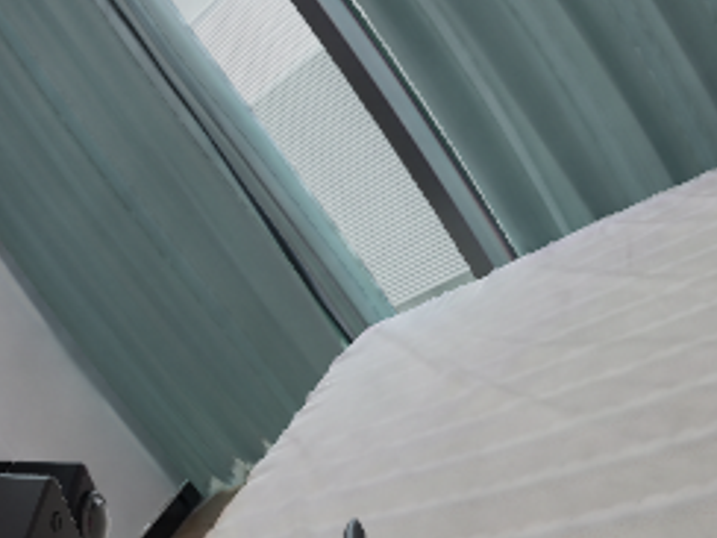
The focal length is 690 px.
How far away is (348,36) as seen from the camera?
5.619 feet

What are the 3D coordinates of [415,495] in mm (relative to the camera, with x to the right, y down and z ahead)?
(66, 255, 749)

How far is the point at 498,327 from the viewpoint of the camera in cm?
106.0

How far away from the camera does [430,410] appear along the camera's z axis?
93.8cm

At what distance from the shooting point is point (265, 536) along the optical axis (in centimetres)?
88.5

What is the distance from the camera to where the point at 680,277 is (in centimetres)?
82.5

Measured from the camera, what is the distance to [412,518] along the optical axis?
0.70 m

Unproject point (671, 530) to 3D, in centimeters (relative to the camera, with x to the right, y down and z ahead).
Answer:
(23.9, 19.1, 45.8)

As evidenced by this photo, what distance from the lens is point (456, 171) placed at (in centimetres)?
185.6

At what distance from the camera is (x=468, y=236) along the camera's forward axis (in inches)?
70.60

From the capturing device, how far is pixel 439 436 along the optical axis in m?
0.85
